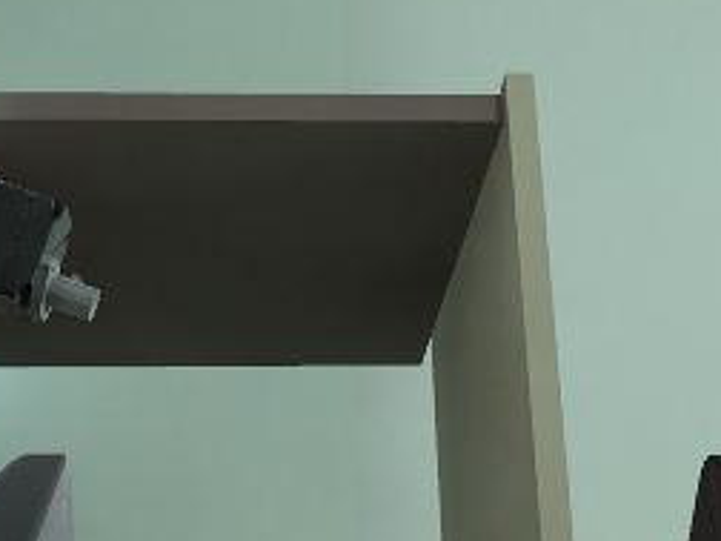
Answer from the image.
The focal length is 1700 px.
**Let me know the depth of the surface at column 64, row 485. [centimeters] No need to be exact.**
10 cm

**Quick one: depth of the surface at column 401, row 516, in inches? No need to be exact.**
71 in

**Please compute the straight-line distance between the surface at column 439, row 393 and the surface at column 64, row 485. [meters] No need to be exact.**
1.29 m

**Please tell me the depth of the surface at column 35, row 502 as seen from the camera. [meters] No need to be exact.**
0.09 m

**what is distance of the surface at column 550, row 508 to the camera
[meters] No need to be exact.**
0.97 m

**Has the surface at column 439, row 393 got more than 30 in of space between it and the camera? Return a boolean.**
true

